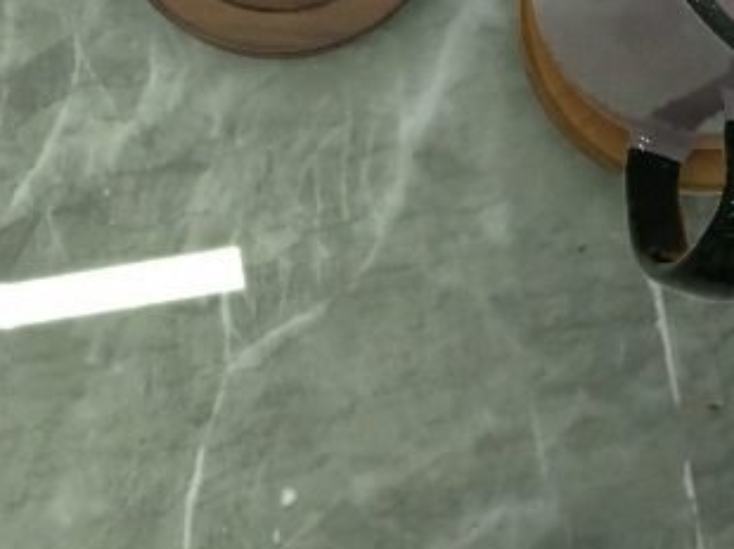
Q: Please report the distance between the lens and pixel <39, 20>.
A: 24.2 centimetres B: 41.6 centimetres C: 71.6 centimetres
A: A
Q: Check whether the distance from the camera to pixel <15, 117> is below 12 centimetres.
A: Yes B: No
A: B
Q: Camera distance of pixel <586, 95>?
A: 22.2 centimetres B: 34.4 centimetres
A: A
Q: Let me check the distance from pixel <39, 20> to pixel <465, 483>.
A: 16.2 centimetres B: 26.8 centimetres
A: A
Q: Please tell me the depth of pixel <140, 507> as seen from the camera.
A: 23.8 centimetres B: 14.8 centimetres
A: A
